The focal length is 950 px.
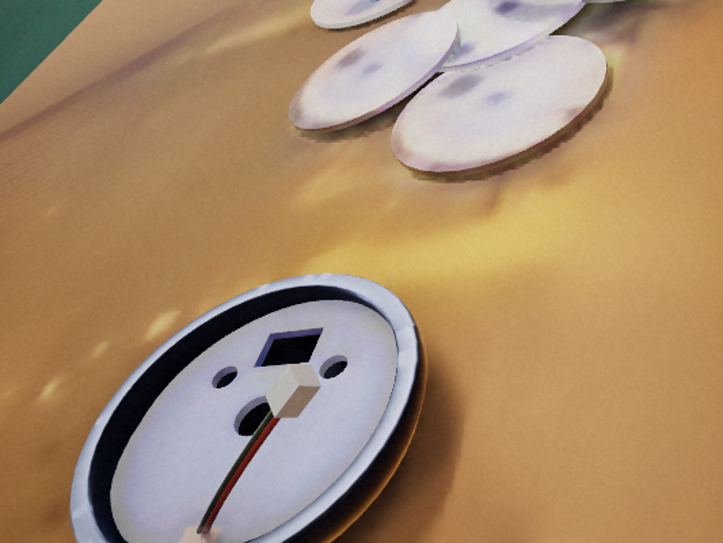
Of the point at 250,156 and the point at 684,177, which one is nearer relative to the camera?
the point at 684,177

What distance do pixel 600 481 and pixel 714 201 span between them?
0.06 metres

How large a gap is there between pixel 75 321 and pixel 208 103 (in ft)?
0.33

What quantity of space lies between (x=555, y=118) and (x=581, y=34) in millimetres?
41

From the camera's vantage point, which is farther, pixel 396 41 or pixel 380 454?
pixel 396 41

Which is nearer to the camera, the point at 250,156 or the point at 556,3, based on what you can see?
the point at 556,3

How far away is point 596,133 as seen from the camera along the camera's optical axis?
19.9 centimetres

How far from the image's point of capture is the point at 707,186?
0.17 metres

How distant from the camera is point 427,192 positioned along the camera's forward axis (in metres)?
0.21

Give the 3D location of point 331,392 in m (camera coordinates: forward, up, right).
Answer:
(0.158, -0.020, -0.005)

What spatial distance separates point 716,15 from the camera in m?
0.21

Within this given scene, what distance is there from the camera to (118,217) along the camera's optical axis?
0.901 feet

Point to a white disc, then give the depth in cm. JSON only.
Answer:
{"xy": [520, 121], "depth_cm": 21.1}

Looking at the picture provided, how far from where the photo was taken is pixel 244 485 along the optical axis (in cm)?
15.1

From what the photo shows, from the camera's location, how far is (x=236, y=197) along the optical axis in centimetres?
25.1

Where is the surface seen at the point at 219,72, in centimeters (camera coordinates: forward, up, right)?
(32.9, 6.9, -4.9)

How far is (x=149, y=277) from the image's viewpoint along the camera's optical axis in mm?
239

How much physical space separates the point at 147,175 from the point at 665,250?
0.17 m
